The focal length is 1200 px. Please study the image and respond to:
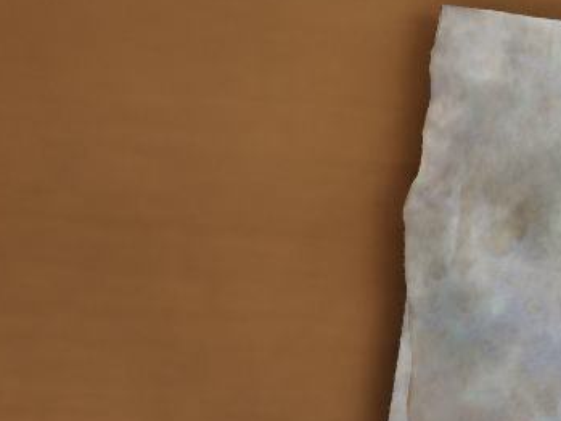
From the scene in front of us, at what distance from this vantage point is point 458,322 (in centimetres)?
19.0

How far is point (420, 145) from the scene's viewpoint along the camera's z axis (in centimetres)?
19.2

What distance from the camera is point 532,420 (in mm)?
191

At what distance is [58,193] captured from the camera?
200 millimetres

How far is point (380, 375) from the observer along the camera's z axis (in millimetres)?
199

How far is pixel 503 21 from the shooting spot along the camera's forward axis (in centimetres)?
18.3
